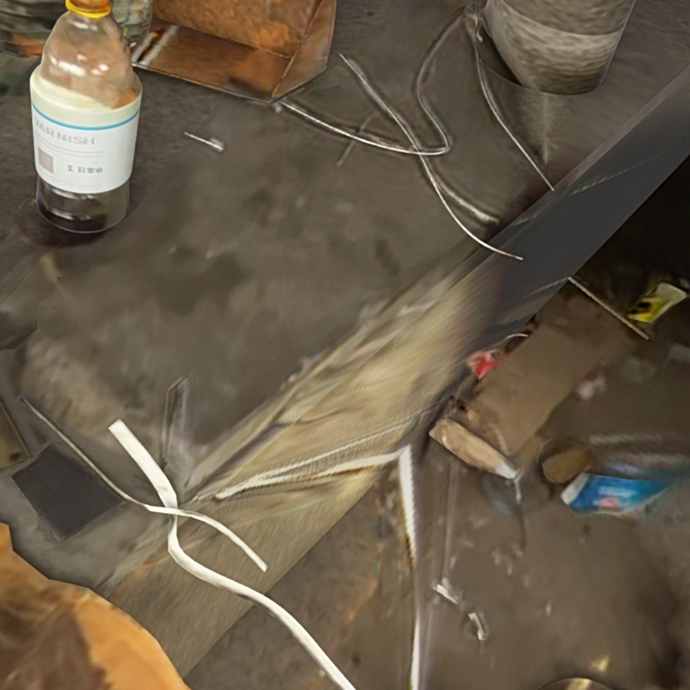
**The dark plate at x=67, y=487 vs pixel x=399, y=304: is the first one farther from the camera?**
No

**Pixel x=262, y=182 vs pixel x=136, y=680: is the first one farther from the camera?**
Yes

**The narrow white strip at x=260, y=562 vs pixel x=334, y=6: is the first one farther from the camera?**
No

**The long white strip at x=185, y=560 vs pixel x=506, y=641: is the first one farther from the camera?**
No

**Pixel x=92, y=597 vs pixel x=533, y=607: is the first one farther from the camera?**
No

